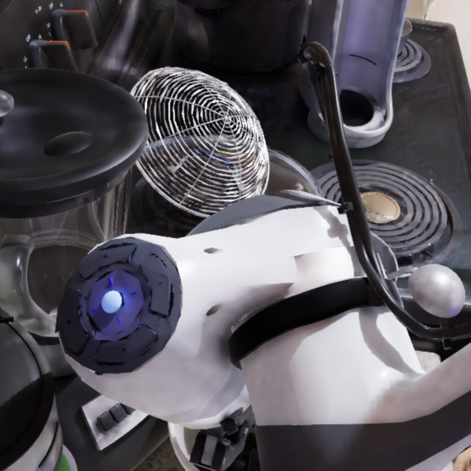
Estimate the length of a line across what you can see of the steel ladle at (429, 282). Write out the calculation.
Actual size ≈ 6.2 cm
Endpoints: (411, 267), (461, 309)
Size in the image = √((461 − 411)² + (309 − 267)²) = 65 px
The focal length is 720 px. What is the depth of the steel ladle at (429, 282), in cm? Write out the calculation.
Depth = focal length × actual size / size in the image = 720 × 6.2 / 65 = 68.7 cm
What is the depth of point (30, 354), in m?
0.44
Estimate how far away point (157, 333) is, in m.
0.34
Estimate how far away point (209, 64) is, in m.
1.20
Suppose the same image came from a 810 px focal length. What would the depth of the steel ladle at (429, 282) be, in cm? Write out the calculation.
Depth = focal length × actual size / size in the image = 810 × 6.2 / 65 = 77.3 cm
